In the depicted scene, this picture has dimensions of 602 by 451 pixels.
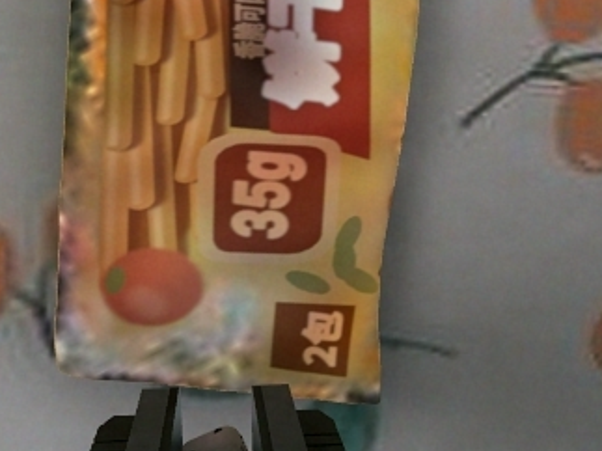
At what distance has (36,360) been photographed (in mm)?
207

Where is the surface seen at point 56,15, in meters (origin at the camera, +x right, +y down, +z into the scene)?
(-0.057, -0.049, 0.194)

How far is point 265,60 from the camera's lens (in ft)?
0.577

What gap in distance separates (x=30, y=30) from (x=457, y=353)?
12.9 cm

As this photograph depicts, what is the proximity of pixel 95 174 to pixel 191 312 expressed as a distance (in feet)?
0.117

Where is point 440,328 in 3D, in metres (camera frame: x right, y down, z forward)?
(0.034, 0.025, 0.213)

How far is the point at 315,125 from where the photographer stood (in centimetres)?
17.9

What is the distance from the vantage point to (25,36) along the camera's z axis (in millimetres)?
194

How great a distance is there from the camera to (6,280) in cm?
20.3

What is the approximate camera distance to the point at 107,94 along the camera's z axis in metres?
0.173

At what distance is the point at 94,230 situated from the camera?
0.177m

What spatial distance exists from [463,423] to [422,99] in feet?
0.267

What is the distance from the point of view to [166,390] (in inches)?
5.89

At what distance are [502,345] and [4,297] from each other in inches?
4.84

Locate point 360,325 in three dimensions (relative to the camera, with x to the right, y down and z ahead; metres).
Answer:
(0.013, 0.022, 0.189)

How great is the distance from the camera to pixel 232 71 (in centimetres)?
17.6

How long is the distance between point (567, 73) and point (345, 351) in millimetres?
84

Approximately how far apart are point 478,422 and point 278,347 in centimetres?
6.2
